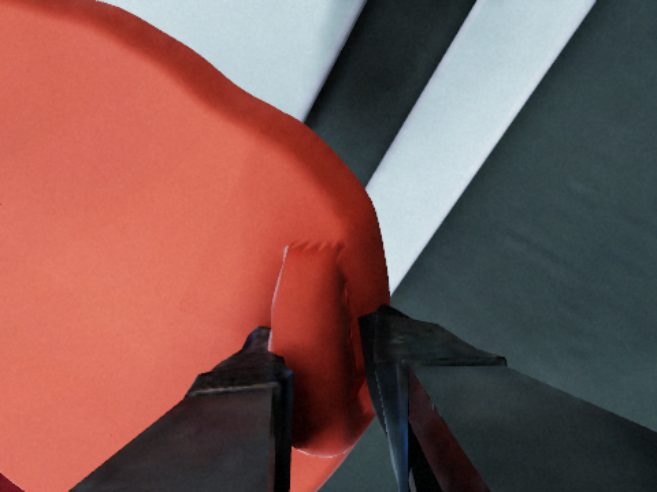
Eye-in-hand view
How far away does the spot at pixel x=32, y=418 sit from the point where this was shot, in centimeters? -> Roughly 17.7 cm from the viewpoint.
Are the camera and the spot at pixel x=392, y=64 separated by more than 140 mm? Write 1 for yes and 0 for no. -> 1
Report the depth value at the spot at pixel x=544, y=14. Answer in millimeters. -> The depth is 209 mm.
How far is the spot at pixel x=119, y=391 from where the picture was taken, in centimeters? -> Depth: 16.3 cm.
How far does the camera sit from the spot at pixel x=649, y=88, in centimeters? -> Its depth is about 21.4 cm.
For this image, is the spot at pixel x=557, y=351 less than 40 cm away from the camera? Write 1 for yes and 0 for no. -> 1
